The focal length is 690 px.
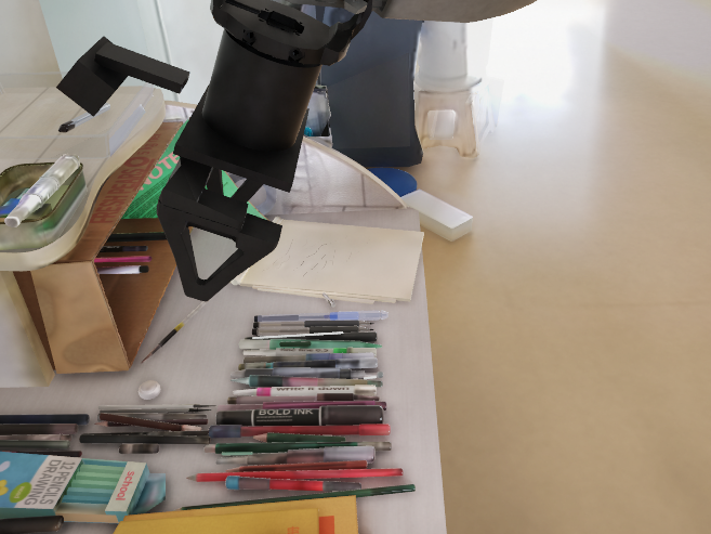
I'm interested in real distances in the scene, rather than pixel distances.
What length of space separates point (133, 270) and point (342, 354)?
0.921 ft

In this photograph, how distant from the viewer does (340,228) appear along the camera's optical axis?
2.775 ft

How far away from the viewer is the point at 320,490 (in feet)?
1.793

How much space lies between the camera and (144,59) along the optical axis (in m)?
0.395

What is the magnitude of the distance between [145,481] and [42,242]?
20.5 cm

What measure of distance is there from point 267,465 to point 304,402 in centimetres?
6.9

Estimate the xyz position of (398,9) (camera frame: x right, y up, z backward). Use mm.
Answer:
(24, 145, -383)

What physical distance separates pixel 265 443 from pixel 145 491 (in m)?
0.099

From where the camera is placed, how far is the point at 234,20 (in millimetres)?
354

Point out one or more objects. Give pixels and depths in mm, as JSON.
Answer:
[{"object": "clear plastic tray", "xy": [61, 146], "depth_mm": 658}, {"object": "dark grey pen", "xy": [324, 329], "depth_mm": 691}, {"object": "blue pencil pack", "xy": [33, 492], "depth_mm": 541}, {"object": "cream notepad", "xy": [347, 269], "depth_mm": 776}]

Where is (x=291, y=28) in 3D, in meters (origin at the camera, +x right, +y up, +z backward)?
(-0.036, 0.135, -0.390)

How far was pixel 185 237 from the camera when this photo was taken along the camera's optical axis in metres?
0.394

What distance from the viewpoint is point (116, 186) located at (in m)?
0.696

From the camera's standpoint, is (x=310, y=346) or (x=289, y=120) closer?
(x=289, y=120)

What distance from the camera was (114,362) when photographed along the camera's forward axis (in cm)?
65.6

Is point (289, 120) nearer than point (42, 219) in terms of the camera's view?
Yes

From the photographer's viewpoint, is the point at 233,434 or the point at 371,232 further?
the point at 371,232

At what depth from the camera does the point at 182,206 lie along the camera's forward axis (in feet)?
1.207
